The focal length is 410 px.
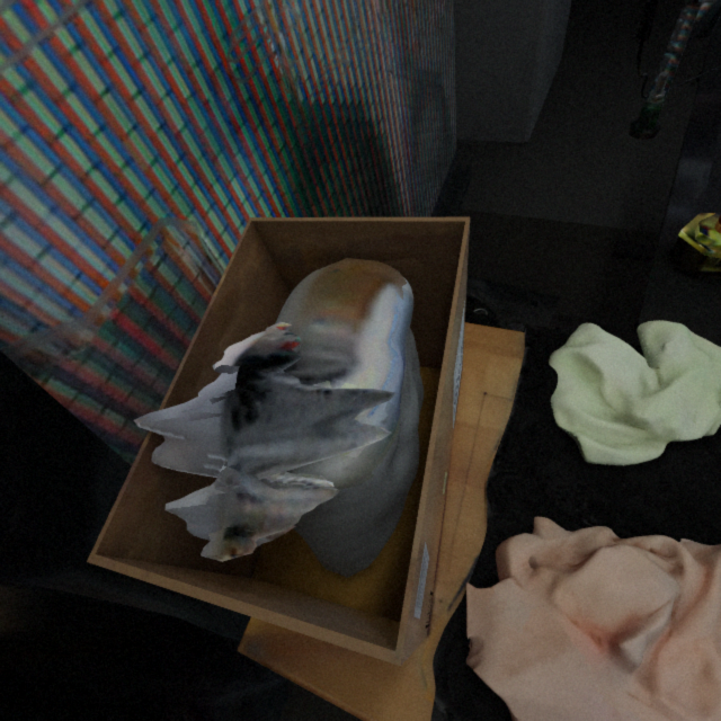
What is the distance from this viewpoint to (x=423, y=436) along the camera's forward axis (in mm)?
642

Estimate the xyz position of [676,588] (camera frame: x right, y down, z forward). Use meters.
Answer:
(0.338, 0.244, 0.439)

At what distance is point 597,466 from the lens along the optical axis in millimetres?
572

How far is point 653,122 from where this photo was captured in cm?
48.7

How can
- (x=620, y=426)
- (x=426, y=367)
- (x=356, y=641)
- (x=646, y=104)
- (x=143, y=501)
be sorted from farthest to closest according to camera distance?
(x=426, y=367) → (x=620, y=426) → (x=646, y=104) → (x=143, y=501) → (x=356, y=641)

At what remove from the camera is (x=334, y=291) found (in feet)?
1.349

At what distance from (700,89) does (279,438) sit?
4.713 ft

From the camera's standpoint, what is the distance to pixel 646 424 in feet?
1.806

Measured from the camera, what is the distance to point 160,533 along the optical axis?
398 mm

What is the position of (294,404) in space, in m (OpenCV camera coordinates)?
(-0.049, 0.033, 0.303)

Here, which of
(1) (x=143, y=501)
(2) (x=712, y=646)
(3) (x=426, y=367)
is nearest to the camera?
(1) (x=143, y=501)

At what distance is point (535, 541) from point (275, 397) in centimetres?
40.0

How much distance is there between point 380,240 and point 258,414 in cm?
27.4

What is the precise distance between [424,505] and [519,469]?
339 mm

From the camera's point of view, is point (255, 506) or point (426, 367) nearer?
point (255, 506)

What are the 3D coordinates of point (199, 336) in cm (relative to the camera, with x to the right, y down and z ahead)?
(-16.9, -2.6, 43.2)

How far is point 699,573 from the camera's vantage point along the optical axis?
1.492ft

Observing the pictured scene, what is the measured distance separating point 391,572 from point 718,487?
17.31 inches

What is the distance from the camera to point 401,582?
0.544 metres

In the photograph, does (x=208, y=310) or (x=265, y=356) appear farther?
(x=208, y=310)

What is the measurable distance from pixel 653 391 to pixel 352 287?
1.511ft

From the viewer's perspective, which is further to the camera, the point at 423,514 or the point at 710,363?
the point at 710,363

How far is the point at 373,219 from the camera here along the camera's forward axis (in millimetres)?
467
